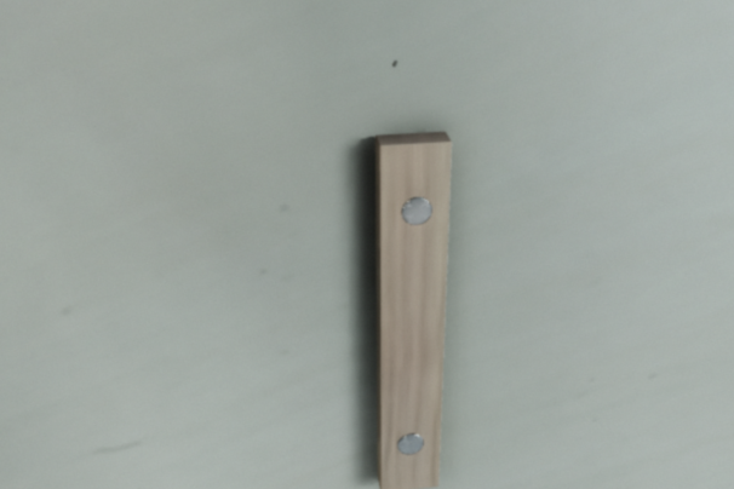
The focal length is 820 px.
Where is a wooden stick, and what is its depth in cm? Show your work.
Location: (418, 194)
Edge pixels: (376, 312), (445, 312)
Size in pixels = 445 - 376 = 69 px
Physical size ≈ 1.8 cm
Depth = focal length * physical size / size in pixels = 820 * 1.8 / 69 = 21.4 cm
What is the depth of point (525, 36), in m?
0.190
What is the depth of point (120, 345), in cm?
21.4
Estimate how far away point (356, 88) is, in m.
0.191
